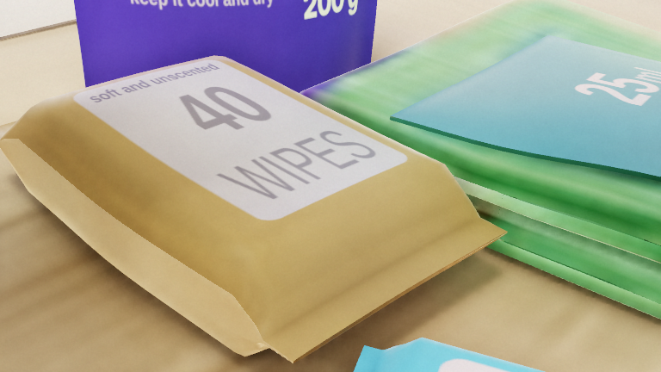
range the teal flat sachet at 549,83 to the gold pack at 256,249: 14cm
the teal flat sachet at 549,83 distance from viewpoint: 28cm
range to the spot at 336,293: 19cm
closer to viewer the gold pack at 256,249 vs the spot at 645,67: the gold pack at 256,249
which farther the spot at 423,240 or the spot at 155,72: the spot at 155,72
farthest of the spot at 110,192 and the spot at 239,9: the spot at 239,9
the spot at 110,192 to the spot at 186,121 dist: 3cm
viewer distance to the spot at 186,121: 23cm
